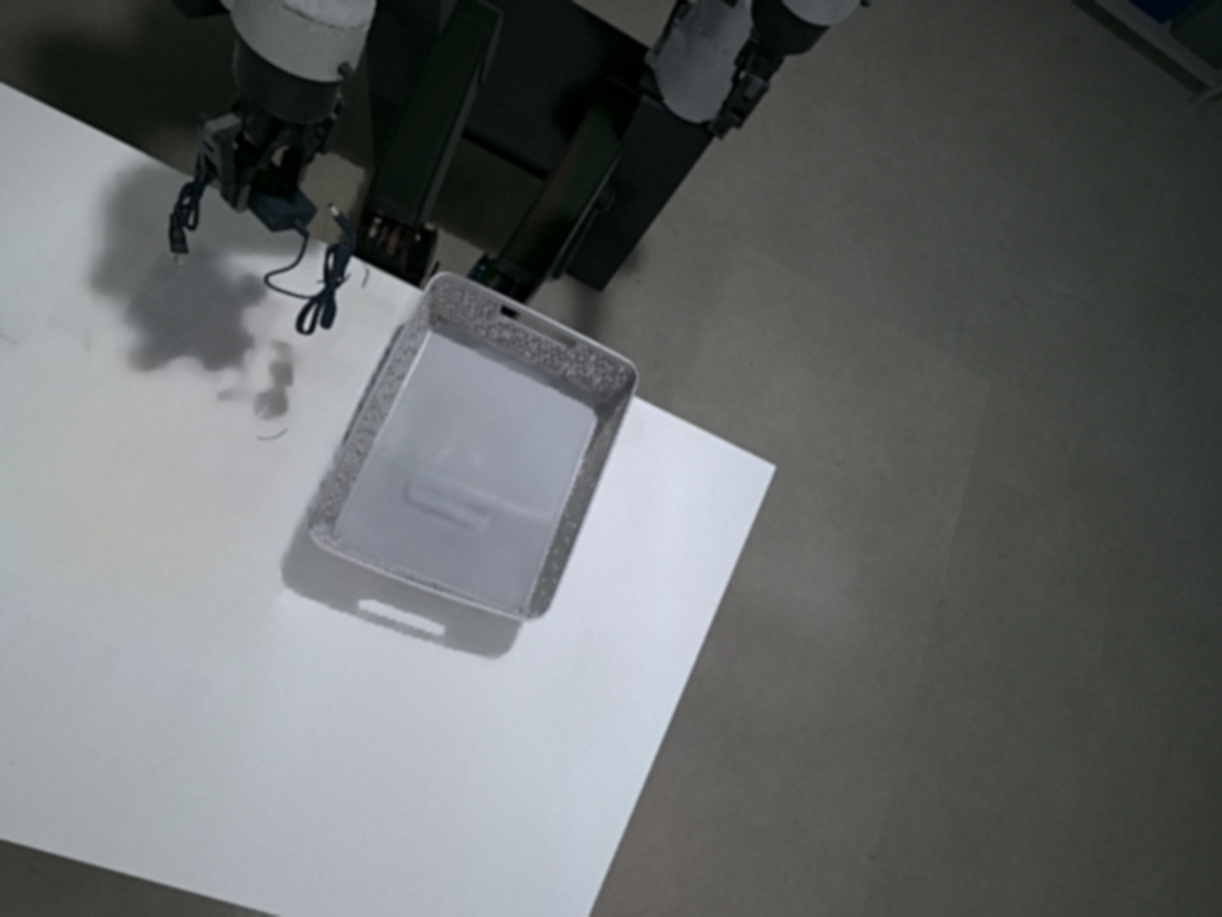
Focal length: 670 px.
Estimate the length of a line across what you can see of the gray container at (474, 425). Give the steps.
Physical size ≈ 29.6 cm
Opposite edges: (366, 400), (593, 502)
Size in pixels = sqrt((593 - 366)^2 + (502 - 400)^2) = 249 px
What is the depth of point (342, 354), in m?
0.884
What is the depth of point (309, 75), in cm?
49.3
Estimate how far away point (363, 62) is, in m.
1.734
